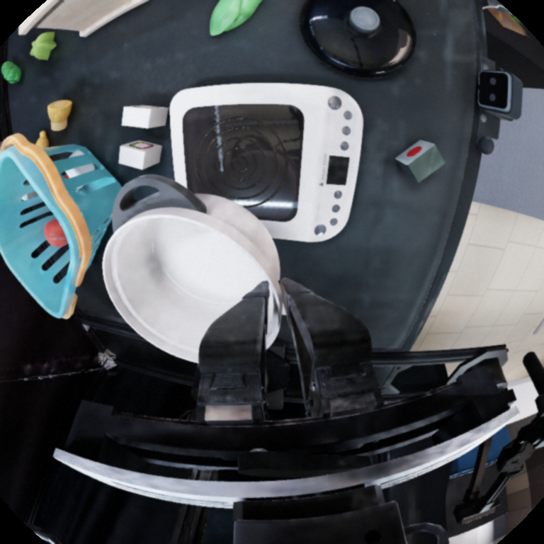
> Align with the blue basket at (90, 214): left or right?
Left
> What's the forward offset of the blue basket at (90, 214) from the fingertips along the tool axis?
About 9.1 centimetres
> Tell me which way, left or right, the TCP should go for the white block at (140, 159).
Left
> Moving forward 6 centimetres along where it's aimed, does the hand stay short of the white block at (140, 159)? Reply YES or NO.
YES
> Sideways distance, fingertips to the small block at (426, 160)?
Right by 14.3 centimetres
